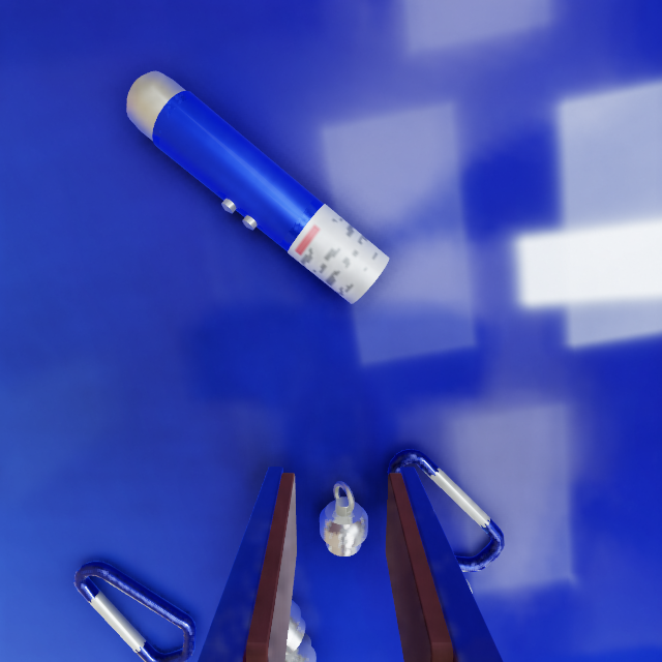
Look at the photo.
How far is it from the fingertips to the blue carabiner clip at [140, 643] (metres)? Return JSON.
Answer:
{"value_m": 0.085}
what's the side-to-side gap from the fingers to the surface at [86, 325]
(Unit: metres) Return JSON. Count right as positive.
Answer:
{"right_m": -0.065}
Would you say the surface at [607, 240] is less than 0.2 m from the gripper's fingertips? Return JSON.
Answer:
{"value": true}
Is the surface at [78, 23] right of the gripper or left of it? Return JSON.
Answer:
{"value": "left"}
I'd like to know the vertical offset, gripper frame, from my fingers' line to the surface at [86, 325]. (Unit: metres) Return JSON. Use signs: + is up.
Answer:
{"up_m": 0.044}
